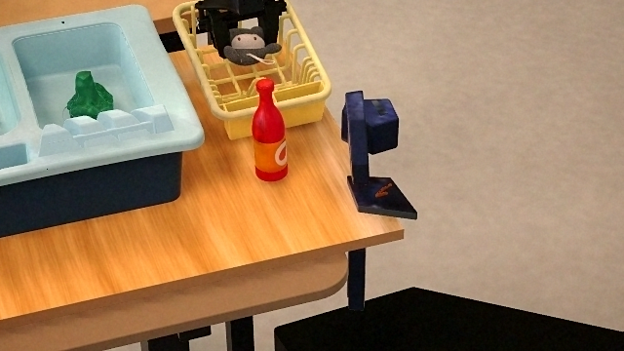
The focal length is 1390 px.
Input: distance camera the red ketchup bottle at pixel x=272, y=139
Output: Approximately 137 cm.
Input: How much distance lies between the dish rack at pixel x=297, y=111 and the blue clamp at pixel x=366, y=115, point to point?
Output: Approximately 11 cm.
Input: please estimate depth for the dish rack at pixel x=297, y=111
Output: Approximately 145 cm.
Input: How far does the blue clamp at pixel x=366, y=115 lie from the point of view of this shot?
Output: Approximately 137 cm.
